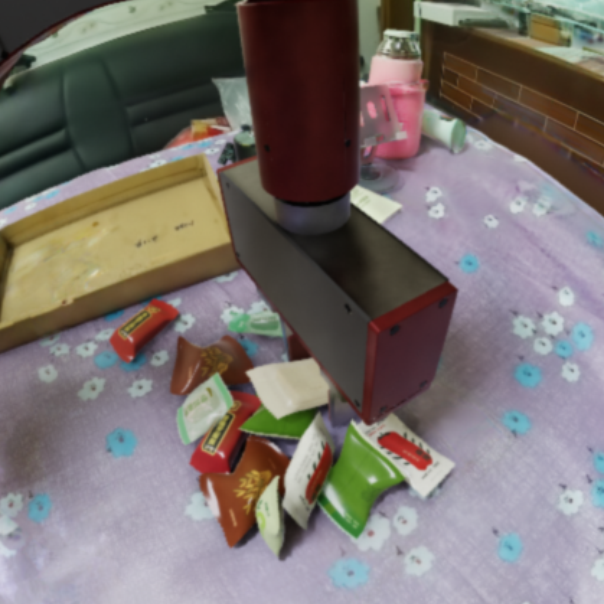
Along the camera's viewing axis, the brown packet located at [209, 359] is 32.2 cm out.
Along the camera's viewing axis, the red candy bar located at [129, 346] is 35.6 cm out.
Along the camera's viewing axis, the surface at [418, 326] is 16.8 cm out.
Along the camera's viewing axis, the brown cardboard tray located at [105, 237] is 48.7 cm out.
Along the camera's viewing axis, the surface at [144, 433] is 30.8 cm out.
